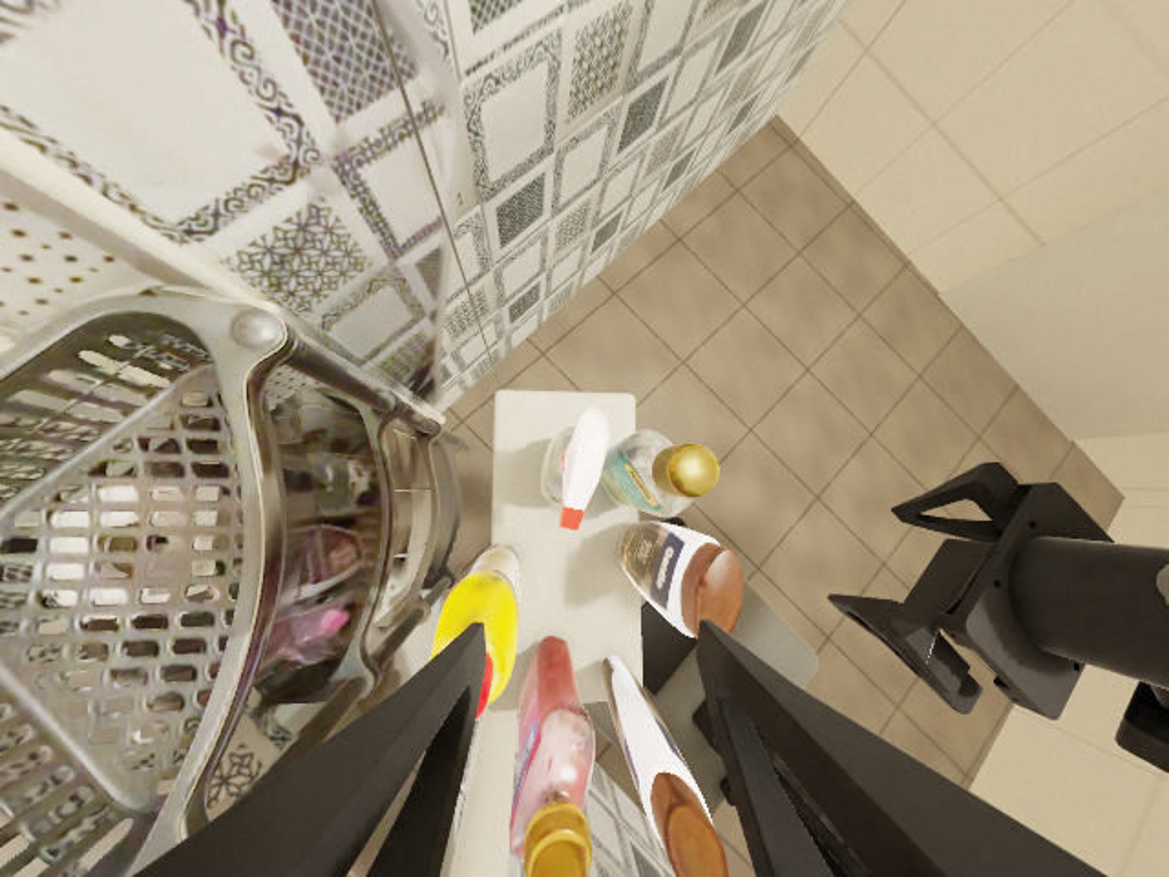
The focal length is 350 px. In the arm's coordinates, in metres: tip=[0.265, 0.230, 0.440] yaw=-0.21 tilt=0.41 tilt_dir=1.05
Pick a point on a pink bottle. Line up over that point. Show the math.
Pink bottle: pixel (561, 733)
Going straight down, the gripper lands at: (544, 517)
Error right in the picture ≈ 0.008 m
Error up in the picture ≈ -0.143 m
Picture right, in the arm's axes = (cos(yaw), sin(yaw)) = (cos(-0.21), sin(-0.21)) = (0.978, -0.208)
Picture up, in the arm's axes = (-sin(yaw), cos(yaw)) = (0.208, 0.978)
Move = error right · picture right + error up · picture up = 0.008 · (0.978, -0.208) + (-0.143) · (0.208, 0.978) = (-0.022, -0.142) m
Target = tip + move = (0.265, 0.230) + (-0.022, -0.142) = (0.243, 0.088) m
Distance to move = √((-0.022)² + (-0.142)²) = 0.144 m
Lined up before the move (within 0.02 m)? 0.144 ≥ 0.02, so no
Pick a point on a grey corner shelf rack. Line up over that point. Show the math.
Grey corner shelf rack: pixel (249, 433)
Going straight down, the gripper lands at: (544, 517)
Error right in the picture ≈ -0.194 m
Error up in the picture ≈ 0.075 m
Picture right, in the arm's axes = (cos(yaw), sin(yaw)) = (cos(-0.21), sin(-0.21)) = (0.978, -0.208)
Picture up, in the arm's axes = (-sin(yaw), cos(yaw)) = (0.208, 0.978)
Move = error right · picture right + error up · picture up = -0.194 · (0.978, -0.208) + 0.075 · (0.208, 0.978) = (-0.174, 0.114) m
Target = tip + move = (0.265, 0.230) + (-0.174, 0.114) = (0.091, 0.344) m
Distance to move = √((-0.174)² + 0.114²) = 0.208 m
Lined up before the move (within 0.02 m)? 0.208 ≥ 0.02, so no
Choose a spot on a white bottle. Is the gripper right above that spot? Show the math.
White bottle: pixel (671, 804)
Going straight down, the gripper lands at: (544, 517)
Error right in the picture ≈ 0.078 m
Error up in the picture ≈ -0.170 m
Picture right, in the arm's axes = (cos(yaw), sin(yaw)) = (cos(-0.21), sin(-0.21)) = (0.978, -0.208)
Picture up, in the arm's axes = (-sin(yaw), cos(yaw)) = (0.208, 0.978)
Move = error right · picture right + error up · picture up = 0.078 · (0.978, -0.208) + (-0.170) · (0.208, 0.978) = (0.041, -0.182) m
Target = tip + move = (0.265, 0.230) + (0.041, -0.182) = (0.306, 0.048) m
Distance to move = √(0.041² + (-0.182)²) = 0.187 m
Lined up (within 0.02 m)? 0.187 ≥ 0.02, so no
